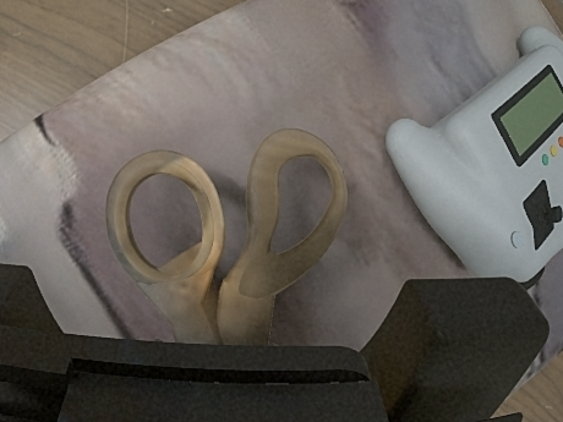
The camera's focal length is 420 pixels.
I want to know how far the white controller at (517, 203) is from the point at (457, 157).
Approx. 1.4 inches

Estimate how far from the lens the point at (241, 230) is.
Approx. 7.9 inches

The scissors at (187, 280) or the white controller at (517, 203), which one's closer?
The scissors

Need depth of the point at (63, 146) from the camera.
Approx. 7.1 inches

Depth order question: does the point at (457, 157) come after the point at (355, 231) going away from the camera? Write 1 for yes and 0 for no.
0

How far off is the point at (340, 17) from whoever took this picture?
Approx. 8.2 inches

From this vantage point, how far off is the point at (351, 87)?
Approx. 8.3 inches

